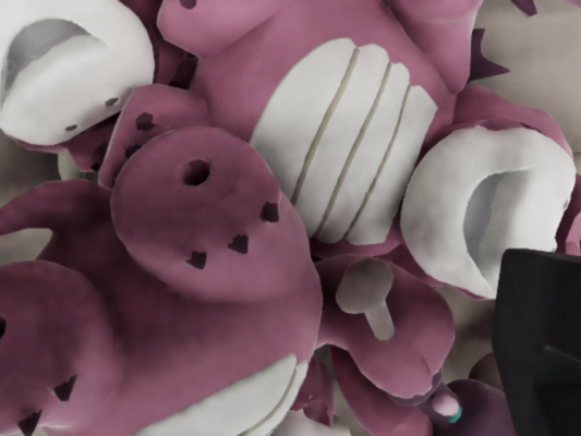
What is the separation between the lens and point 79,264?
8.0cm

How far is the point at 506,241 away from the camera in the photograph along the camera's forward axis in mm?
95

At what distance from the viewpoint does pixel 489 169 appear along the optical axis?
0.097m

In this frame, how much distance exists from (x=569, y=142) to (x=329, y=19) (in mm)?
60

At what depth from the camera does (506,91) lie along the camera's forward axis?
12.6 centimetres

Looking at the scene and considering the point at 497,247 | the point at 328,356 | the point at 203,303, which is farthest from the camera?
the point at 328,356

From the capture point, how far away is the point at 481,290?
0.341 ft

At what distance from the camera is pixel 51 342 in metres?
0.065

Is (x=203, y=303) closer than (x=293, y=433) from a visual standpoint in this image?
Yes

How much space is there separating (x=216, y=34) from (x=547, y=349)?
0.190 ft

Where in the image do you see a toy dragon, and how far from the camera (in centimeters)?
[155,340], 7.4 centimeters

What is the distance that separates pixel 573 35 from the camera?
0.122m

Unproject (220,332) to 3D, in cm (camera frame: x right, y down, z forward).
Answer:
(-0.8, 1.3, 7.6)

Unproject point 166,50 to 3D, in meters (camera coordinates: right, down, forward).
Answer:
(-0.019, -0.026, 0.107)

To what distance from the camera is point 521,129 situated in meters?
0.099

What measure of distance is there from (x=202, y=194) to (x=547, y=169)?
5.2 cm

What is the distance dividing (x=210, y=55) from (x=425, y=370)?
0.171 feet

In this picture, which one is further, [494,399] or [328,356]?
[328,356]
